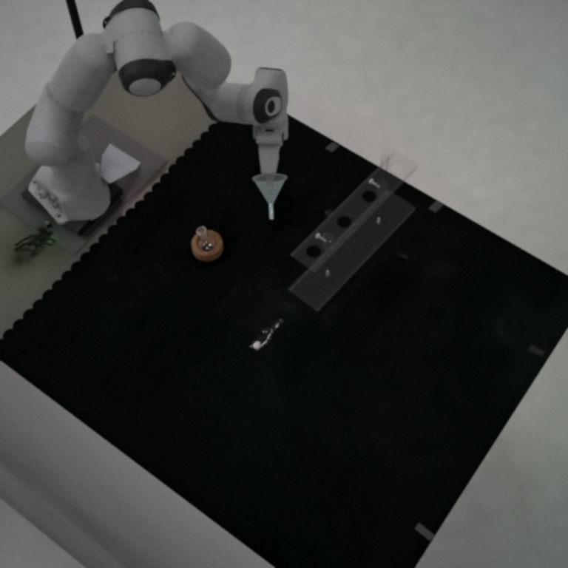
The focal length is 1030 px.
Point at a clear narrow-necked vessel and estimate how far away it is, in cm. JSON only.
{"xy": [262, 333], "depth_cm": 252.7}
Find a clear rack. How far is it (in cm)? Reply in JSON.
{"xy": [374, 220], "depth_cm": 268.3}
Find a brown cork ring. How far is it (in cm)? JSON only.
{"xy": [220, 248], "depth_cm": 262.6}
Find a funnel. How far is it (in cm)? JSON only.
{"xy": [269, 191], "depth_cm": 266.4}
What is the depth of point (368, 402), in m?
2.434
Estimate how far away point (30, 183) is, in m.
2.719
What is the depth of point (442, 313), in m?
2.551
